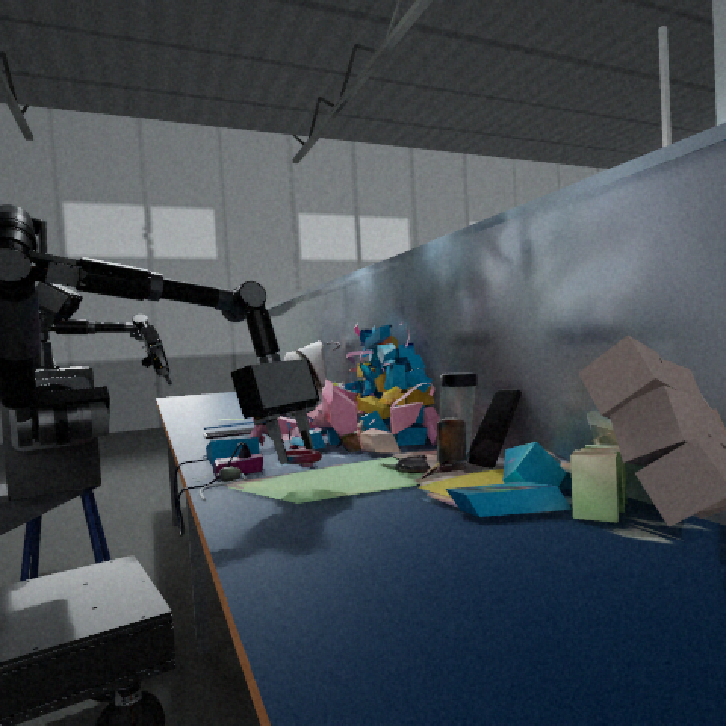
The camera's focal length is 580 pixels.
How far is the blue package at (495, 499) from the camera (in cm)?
82.4
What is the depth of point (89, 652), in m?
1.278
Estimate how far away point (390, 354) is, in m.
1.433
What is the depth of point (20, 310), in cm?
92.5
